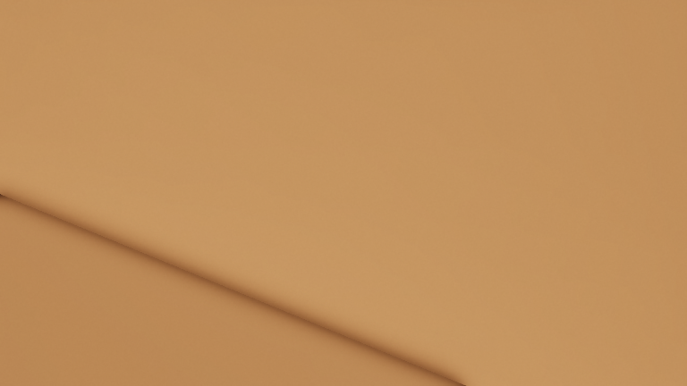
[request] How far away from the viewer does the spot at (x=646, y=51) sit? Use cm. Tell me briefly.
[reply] Approximately 34.1 centimetres.
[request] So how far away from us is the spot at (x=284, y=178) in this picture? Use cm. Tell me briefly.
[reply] Somewhere near 42.6 centimetres.
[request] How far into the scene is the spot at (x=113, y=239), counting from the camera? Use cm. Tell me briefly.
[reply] Estimated at 48.3 centimetres.
